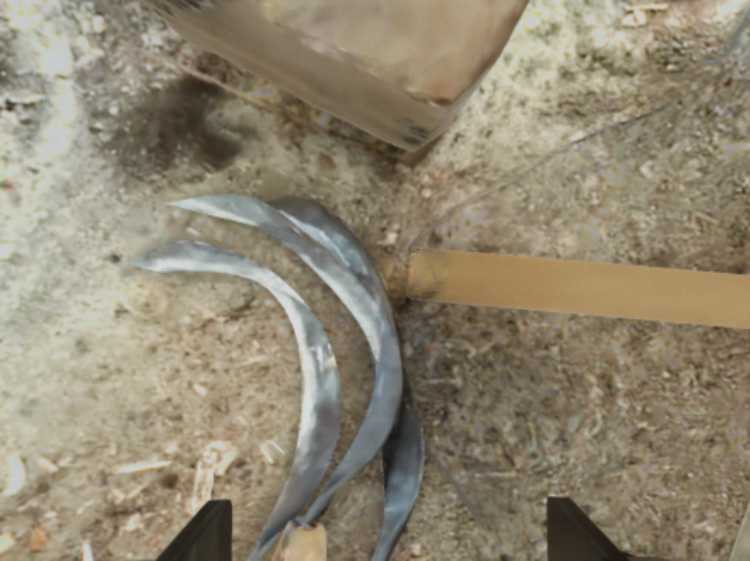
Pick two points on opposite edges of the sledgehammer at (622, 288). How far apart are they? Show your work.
True span: about 3.9 cm
Edge pixels: (620, 317), (625, 264)
Span in pixels = sqrt((625 - 620)^2 + (317 - 264)^2) = 53 px
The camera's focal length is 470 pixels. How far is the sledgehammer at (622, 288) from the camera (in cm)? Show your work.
Depth = focal length * true span / span in pixels = 470 * 3.9 / 53 = 34.6 cm
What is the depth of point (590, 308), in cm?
34.1
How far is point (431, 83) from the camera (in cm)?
19.6
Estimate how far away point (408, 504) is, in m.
0.370
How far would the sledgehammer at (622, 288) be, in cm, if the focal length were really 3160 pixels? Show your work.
Depth = focal length * true span / span in pixels = 3160 * 3.9 / 53 = 232.5 cm
